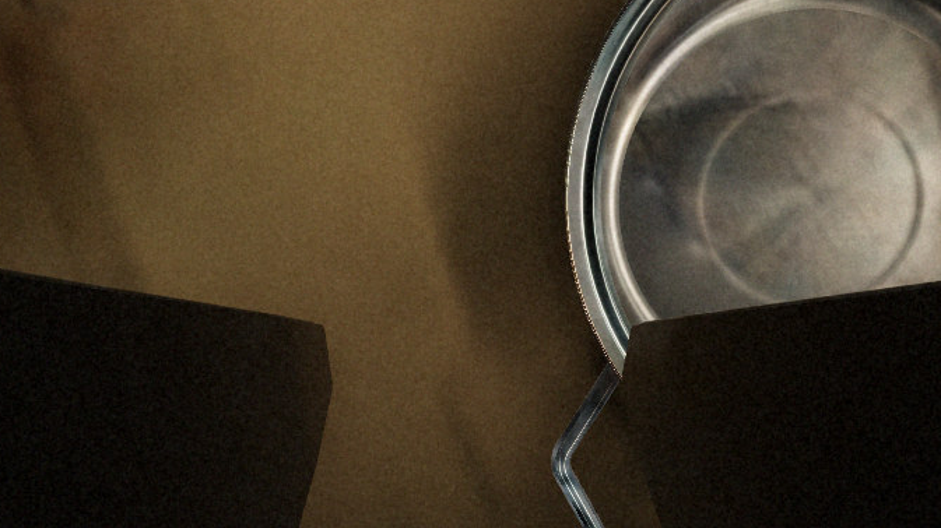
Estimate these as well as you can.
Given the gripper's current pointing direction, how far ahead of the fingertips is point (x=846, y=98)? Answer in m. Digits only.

0.05

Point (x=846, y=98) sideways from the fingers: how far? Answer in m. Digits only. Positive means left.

-0.07

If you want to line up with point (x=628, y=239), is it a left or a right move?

right

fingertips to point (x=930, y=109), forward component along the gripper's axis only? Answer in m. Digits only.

0.05

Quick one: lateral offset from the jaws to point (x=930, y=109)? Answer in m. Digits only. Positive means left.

-0.09

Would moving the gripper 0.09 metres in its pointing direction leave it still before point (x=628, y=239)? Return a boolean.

False

